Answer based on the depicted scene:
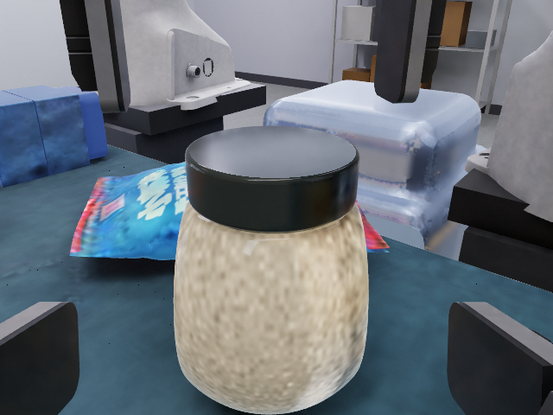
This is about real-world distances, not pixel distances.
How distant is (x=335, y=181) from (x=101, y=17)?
8.0cm

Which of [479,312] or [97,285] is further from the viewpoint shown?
[97,285]

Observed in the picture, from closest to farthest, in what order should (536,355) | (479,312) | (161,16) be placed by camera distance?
(536,355), (479,312), (161,16)

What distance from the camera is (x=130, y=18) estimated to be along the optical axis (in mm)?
502

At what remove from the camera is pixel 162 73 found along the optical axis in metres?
0.52

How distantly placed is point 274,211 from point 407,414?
0.326ft

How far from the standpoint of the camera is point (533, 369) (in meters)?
0.07

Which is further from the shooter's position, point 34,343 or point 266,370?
point 266,370

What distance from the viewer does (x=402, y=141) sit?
45.6 cm

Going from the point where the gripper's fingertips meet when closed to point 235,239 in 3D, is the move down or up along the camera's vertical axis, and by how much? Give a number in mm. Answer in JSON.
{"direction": "up", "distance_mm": 21}

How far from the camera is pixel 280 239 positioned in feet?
0.47

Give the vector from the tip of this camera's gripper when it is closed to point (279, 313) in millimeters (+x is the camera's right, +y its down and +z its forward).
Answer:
(4, 1, 27)

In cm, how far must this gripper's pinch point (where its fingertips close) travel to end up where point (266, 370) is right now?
3.7

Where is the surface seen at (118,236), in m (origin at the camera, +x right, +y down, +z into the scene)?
(-0.085, 0.016, 0.251)

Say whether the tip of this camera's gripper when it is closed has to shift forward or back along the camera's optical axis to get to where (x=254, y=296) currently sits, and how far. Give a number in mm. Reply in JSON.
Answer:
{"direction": "forward", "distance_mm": 27}

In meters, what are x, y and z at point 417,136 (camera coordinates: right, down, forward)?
(0.138, -0.070, 0.453)

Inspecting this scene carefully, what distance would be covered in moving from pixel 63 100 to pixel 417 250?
11.95 inches

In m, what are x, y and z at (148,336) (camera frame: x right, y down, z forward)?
(-0.059, 0.060, 0.214)

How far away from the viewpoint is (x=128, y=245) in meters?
0.24

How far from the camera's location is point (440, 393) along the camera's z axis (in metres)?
0.18

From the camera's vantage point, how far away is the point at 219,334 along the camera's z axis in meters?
0.14

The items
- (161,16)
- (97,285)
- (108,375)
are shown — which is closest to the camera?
(108,375)

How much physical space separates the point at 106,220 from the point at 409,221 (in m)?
0.29

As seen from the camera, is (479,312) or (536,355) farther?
(479,312)

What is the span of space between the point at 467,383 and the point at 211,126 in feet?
1.78

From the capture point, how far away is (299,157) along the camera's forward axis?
15.3 centimetres

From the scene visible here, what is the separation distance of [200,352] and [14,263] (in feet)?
0.58
